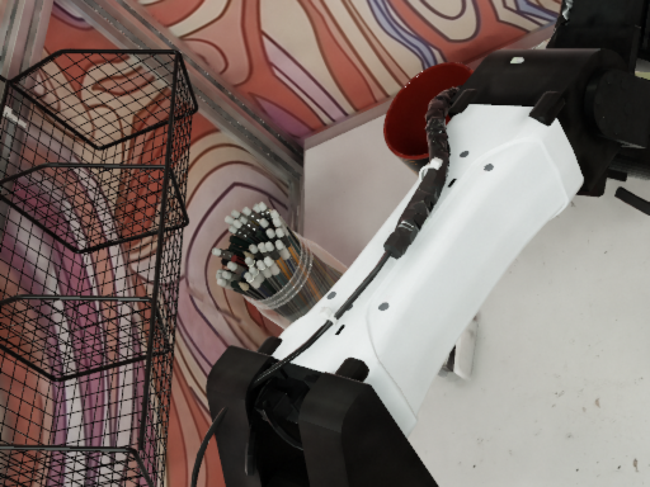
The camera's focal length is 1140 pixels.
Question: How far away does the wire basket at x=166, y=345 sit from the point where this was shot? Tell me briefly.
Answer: Roughly 0.850 m.

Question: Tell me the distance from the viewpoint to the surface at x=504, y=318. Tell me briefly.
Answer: 1.010 m.

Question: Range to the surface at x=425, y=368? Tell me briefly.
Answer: Looks like 0.522 m.

